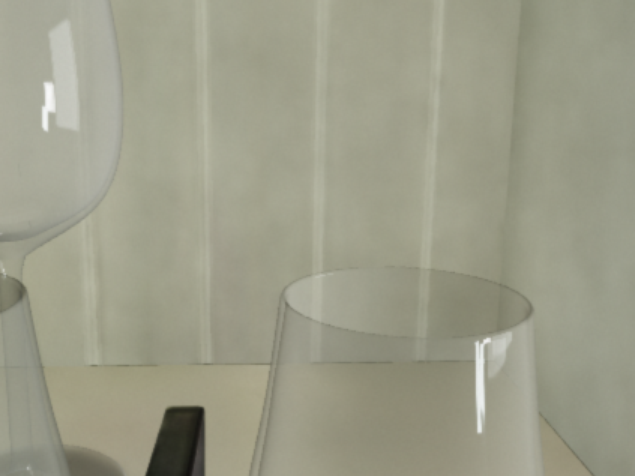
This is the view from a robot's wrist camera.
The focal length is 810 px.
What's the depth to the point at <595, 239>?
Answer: about 14.1 inches
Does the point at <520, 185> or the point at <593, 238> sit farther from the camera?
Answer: the point at <520, 185>
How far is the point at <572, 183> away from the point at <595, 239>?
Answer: about 1.4 inches
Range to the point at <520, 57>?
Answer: about 17.8 inches
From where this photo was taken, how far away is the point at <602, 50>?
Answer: about 13.8 inches
